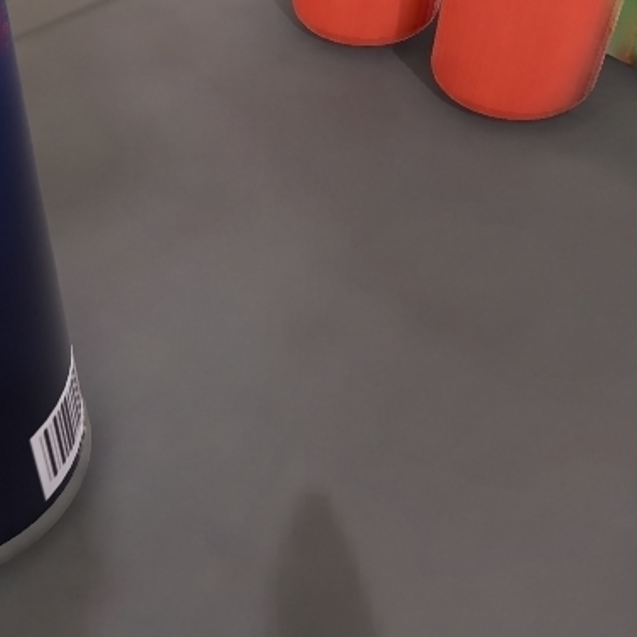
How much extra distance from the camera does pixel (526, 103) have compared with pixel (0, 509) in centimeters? 12.5 centimeters.
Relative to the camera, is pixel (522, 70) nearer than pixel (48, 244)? No.
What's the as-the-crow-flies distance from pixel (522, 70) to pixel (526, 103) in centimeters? 1.3 centimeters.
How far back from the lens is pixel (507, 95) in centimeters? 30.7 centimeters.
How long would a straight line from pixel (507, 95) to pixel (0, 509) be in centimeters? 20.5 centimeters.
